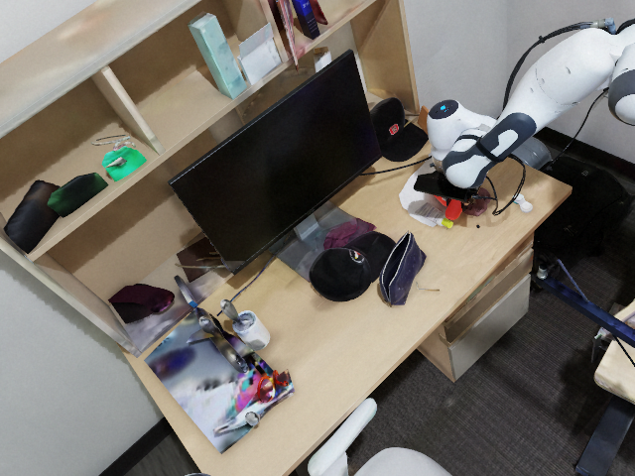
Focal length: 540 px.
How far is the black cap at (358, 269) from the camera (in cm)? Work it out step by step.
True size ≈ 13.8 cm
Opposite edges: (337, 248), (372, 283)
Apparent size = √((372 − 337)² + (283 − 248)²) = 49 px
Distance from the camera = focal length × true size ÷ apparent size = 540 × 13.8 ÷ 49 = 152.1 cm
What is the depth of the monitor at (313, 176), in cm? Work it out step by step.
True size ≈ 52.9 cm
Opposite edges: (215, 248), (375, 132)
Apparent size = √((375 − 215)² + (248 − 132)²) = 198 px
Distance from the camera = focal length × true size ÷ apparent size = 540 × 52.9 ÷ 198 = 144.3 cm
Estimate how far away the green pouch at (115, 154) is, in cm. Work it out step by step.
True size ≈ 8.4 cm
Opposite edges: (101, 164), (132, 142)
Apparent size = √((132 − 101)² + (164 − 142)²) = 38 px
Distance from the camera = focal length × true size ÷ apparent size = 540 × 8.4 ÷ 38 = 119.4 cm
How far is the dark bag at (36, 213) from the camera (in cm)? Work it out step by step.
True size ≈ 15.4 cm
Opposite edges: (16, 244), (55, 185)
Apparent size = √((55 − 16)² + (244 − 185)²) = 71 px
Distance from the camera = focal length × true size ÷ apparent size = 540 × 15.4 ÷ 71 = 117.1 cm
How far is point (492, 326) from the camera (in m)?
1.90
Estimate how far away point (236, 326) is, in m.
1.38
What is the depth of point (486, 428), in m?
1.90
